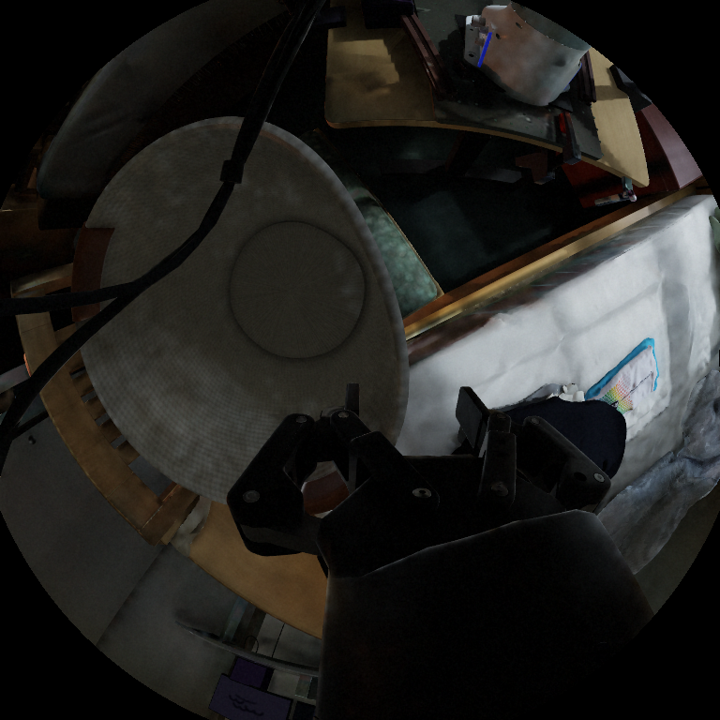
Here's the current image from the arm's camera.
Which one is deeper in the image, the point at (367, 202) or the point at (169, 163)? point at (367, 202)
Straight-line distance, the point at (367, 202) to the point at (375, 500), in cm? 51.3
Which of the point at (517, 310) and the point at (230, 504) is the camera farther from? point at (517, 310)
Can you tell how far the point at (262, 488) is from the camera, in cm? 7.1
Work out how far the point at (586, 209) is from the camera's viewpoint. (Unit: cm) 83.1
how far is it the point at (262, 488) to the point at (517, 310)
(Unit: cm) 55.8
Is it more than 5 centimeters from the camera to the point at (375, 500)? Yes.
